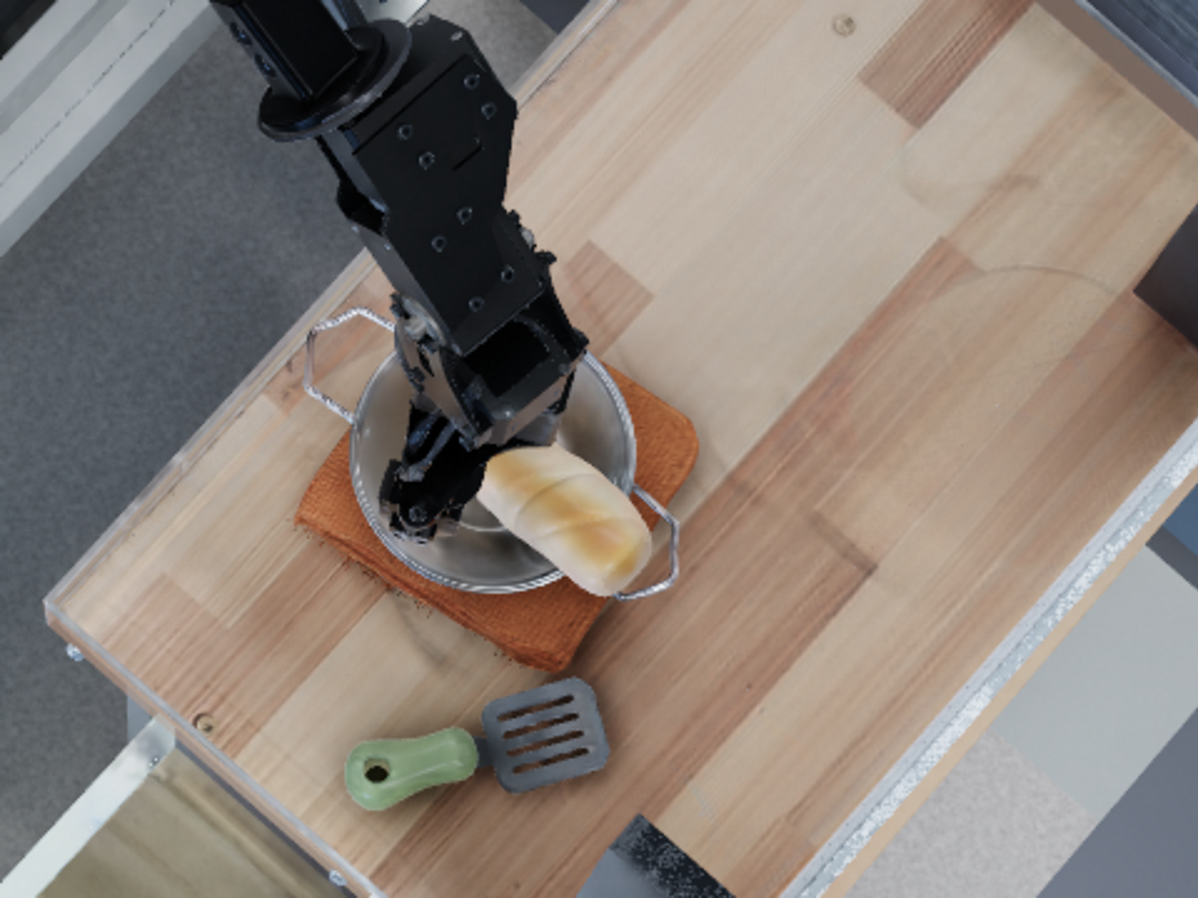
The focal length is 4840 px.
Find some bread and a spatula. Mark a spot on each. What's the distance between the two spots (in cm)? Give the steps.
Bread: pixel (550, 480), depth ≈ 159.0 cm
Spatula: pixel (410, 774), depth ≈ 159.5 cm
Difference across the image ≈ 10.8 cm
Depth difference = 159.5 − 159.0 = 0.5 cm
Distance = √(difference across the image² + depth difference²) = √(10.8² + 0.5²) = 10.8 cm
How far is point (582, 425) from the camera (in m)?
1.632
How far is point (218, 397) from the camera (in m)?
2.158
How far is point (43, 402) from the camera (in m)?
2.147
